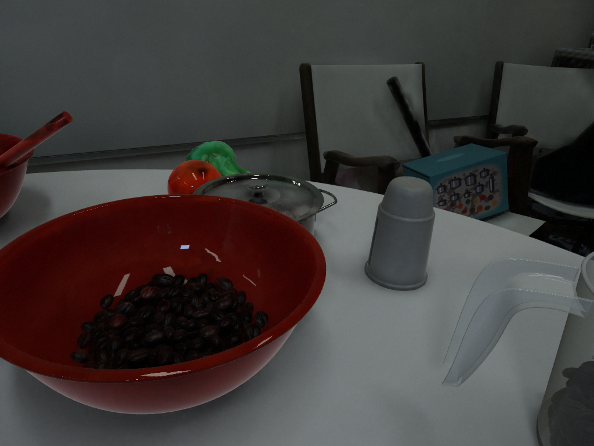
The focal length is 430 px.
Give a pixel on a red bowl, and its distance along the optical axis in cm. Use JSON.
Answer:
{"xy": [44, 315], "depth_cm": 22.1}

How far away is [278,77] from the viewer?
4.182 feet

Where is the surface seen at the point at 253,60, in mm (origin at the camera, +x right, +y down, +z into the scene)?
(-121, -454, 1216)

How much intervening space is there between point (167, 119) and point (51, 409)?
1.056m

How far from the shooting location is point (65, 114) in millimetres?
301

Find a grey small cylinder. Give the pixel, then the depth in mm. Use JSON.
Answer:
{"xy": [399, 251], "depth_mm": 289}

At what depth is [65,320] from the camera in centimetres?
23.1

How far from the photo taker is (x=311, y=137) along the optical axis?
121.8 centimetres

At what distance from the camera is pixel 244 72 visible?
121.7 centimetres

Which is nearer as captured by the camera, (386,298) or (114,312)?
(114,312)

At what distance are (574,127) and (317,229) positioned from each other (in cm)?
166.4

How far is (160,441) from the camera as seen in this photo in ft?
0.617

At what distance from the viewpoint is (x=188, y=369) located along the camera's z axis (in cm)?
15.1

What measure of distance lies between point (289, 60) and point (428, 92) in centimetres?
60.4

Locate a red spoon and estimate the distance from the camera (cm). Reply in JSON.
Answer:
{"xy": [26, 144], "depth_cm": 30.3}

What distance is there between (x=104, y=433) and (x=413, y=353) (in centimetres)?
16.1

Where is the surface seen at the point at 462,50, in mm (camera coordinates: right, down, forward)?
(606, -633, 1594)

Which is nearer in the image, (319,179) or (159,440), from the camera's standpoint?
(159,440)

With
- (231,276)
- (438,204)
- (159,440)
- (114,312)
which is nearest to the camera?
(159,440)

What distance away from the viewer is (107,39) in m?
1.018
